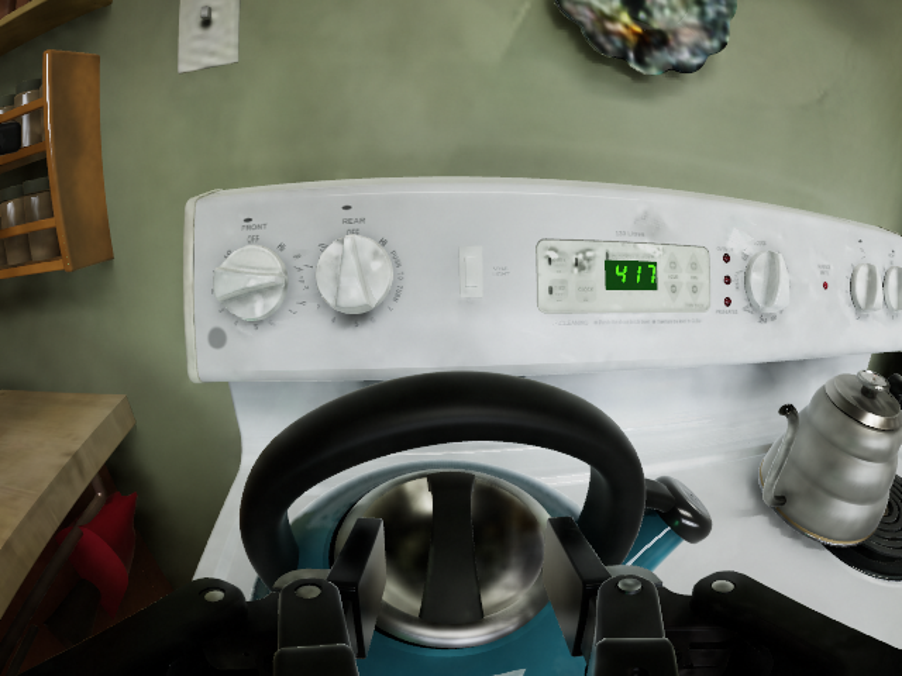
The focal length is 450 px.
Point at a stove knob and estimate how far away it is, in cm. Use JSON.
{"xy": [340, 276], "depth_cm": 27.2}
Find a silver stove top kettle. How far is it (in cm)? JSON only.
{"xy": [828, 492], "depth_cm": 25.3}
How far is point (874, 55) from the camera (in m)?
0.355
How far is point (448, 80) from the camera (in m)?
0.379
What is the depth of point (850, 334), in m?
0.332
